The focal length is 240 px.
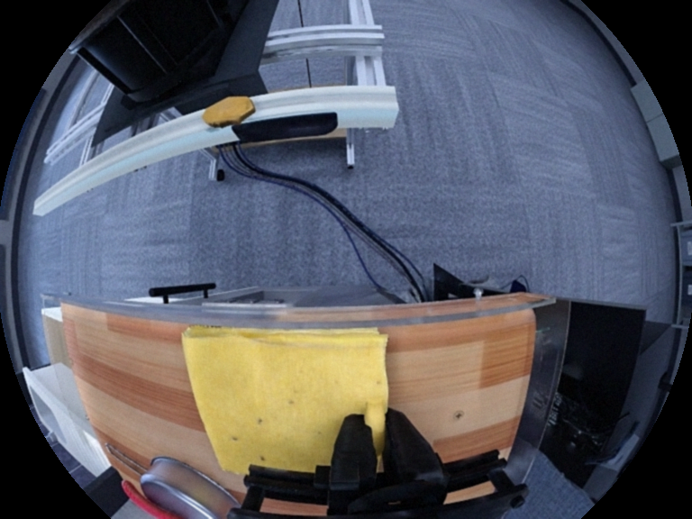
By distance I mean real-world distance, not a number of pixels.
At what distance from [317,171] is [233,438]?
731mm

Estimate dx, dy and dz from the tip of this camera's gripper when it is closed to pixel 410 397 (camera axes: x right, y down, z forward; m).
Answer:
(0.020, -0.012, 0.007)

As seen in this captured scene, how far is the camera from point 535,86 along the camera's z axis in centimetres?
74.7

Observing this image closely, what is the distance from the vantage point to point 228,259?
0.715 meters

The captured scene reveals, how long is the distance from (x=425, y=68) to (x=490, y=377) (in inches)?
43.22

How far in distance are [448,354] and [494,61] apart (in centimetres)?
140.2

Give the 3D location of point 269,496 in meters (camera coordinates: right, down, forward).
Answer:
(-0.028, 0.087, 0.055)

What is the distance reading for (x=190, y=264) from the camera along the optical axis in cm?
71.4

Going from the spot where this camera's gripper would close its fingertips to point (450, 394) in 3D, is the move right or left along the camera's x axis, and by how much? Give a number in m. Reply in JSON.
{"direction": "right", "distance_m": 0.044}

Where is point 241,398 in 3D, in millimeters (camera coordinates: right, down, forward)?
(-56, 74, 105)

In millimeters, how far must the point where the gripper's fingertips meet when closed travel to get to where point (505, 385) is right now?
83

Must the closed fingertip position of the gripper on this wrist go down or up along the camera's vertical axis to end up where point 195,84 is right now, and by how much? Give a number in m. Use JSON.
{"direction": "up", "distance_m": 0.203}

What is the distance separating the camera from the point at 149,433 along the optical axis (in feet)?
0.352

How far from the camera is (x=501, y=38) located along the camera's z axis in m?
0.763

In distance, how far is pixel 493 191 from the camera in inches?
28.37

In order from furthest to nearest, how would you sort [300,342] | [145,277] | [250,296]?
[145,277]
[250,296]
[300,342]

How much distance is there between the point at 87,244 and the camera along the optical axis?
72.2cm

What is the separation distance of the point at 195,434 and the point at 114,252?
111.6 centimetres

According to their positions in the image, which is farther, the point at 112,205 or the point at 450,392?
the point at 112,205

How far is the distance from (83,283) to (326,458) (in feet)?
4.905

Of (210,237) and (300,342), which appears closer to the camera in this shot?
(300,342)

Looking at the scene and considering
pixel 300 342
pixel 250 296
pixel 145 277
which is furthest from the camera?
pixel 145 277

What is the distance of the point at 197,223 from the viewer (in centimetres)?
72.0

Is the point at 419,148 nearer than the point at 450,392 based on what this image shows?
No

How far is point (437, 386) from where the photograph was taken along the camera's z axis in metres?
0.109

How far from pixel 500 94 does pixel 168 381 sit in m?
1.307

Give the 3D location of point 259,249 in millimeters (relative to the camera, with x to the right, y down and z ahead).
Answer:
(-270, -32, 715)
